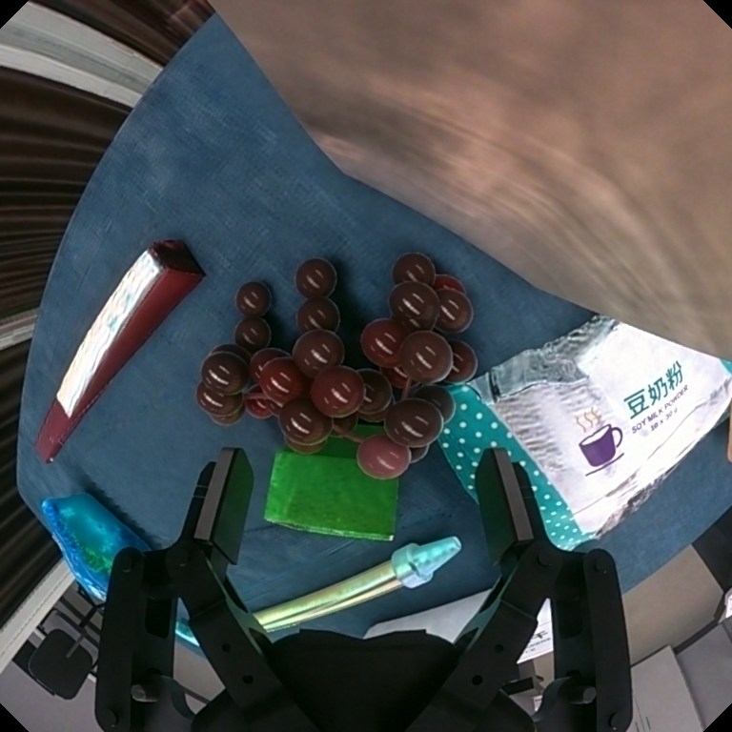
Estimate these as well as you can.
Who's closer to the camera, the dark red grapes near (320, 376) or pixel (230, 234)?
the dark red grapes near (320, 376)

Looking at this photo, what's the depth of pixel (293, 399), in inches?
5.0in

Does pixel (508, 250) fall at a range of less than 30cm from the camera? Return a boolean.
true

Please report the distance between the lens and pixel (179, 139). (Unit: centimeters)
15.1cm

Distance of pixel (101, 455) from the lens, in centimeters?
23.9cm

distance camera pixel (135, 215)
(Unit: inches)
6.6in

